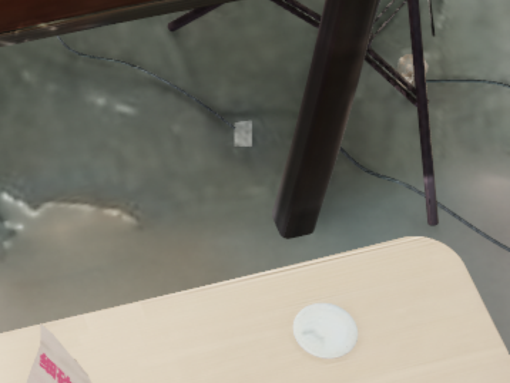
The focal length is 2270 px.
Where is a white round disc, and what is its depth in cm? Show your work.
Location: (316, 333)
Endpoints: (293, 331), (357, 331)
Apparent span = 357 - 293 = 64 px
Physical span ≈ 7.6 cm
Depth = focal length × physical span / apparent span = 2270 × 7.6 / 64 = 269.6 cm
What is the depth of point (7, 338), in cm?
262.5
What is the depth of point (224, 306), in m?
2.671
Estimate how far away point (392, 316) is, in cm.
267.8
